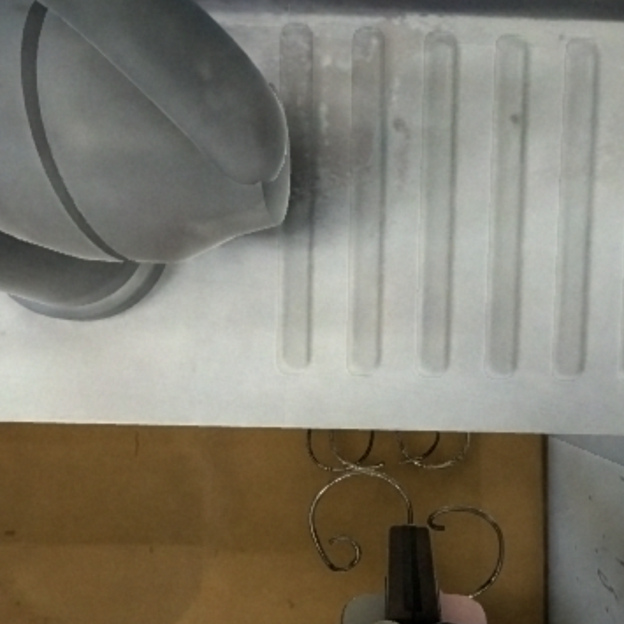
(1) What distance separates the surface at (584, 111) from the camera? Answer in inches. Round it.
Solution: Maybe 4 in.
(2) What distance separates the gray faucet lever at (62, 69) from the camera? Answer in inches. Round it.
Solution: Maybe 2 in.
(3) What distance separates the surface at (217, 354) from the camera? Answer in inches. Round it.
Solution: Maybe 4 in.
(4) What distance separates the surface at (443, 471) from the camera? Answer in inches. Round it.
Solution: Maybe 7 in.
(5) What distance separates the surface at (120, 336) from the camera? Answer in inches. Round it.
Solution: Maybe 5 in.
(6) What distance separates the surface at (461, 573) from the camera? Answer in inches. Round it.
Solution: Maybe 6 in.
